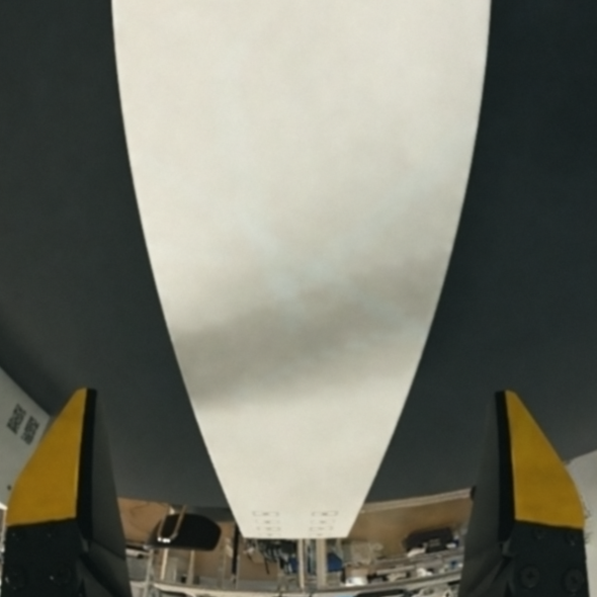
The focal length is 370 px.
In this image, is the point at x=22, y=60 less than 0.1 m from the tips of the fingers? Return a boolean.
False

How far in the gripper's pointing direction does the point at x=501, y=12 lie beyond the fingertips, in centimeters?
~10.5 cm

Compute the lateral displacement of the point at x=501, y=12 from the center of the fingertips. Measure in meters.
Right by 0.096 m

